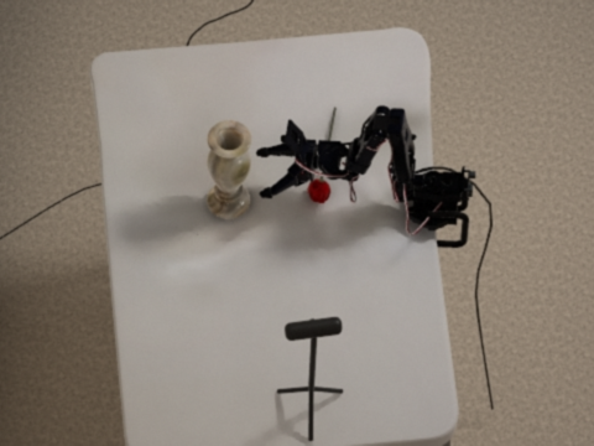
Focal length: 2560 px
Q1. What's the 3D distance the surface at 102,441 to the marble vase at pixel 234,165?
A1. Straight-line distance, the surface at 102,441 to the marble vase at pixel 234,165: 0.97 meters.

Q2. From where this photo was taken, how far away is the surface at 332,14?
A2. The surface at 332,14 sits 5.61 meters from the camera.

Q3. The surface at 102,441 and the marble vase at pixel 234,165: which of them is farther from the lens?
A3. Of the surface at 102,441 and the marble vase at pixel 234,165, the more remote from the camera is the surface at 102,441.

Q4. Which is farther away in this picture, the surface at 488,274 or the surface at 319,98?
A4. Of the surface at 488,274 and the surface at 319,98, the one farther from the camera is the surface at 488,274.

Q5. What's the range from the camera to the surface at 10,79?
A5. From where the picture was taken, the surface at 10,79 is about 5.50 meters away.

